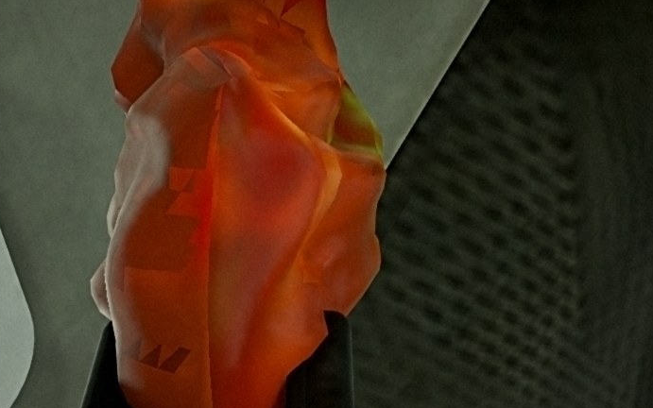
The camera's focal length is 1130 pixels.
Input: Please determine how far apart the orange snack bag at (234, 286) and the spot at (184, 158) are. (in cm) Use a full sentence.
Output: The vector from the orange snack bag at (234, 286) to the spot at (184, 158) has a length of 1.2 cm.
Input: Distance from camera: which is greater, the spot at (505, 247) or the orange snack bag at (234, 286)? Use a full sentence.
Output: Ranking the spot at (505, 247) and the orange snack bag at (234, 286) by depth, the farther comes out as the spot at (505, 247).
Input: Not the pixel distance, the real one: how far is the spot at (50, 72) from the spot at (489, 87), in cm? Use a full sentence.
Output: Measured point to point, the spot at (50, 72) and the spot at (489, 87) are 27.3 cm apart.
Input: Distance of the spot at (184, 158) from the lens, in cm? Use a full sentence.
Output: From where the picture was taken, the spot at (184, 158) is about 8.6 cm away.
Input: The spot at (69, 101) to the spot at (158, 124), how far, in cm? Use a full sentence.
Output: The straight-line distance between the spot at (69, 101) and the spot at (158, 124) is 21.1 cm.
Input: Can you tell how far the spot at (158, 124) is from the camera, in cm? Use a full sentence.
Output: The estimated depth of the spot at (158, 124) from the camera is 9.1 cm.
Input: Less than 10 cm from the camera: is that where the spot at (50, 72) is?
Output: no
Input: Depth-wise, which is further back, the spot at (19, 214) or the spot at (489, 87)? Use a full sentence.
Output: Of the pair the spot at (19, 214) and the spot at (489, 87), the one farther out is the spot at (489, 87).
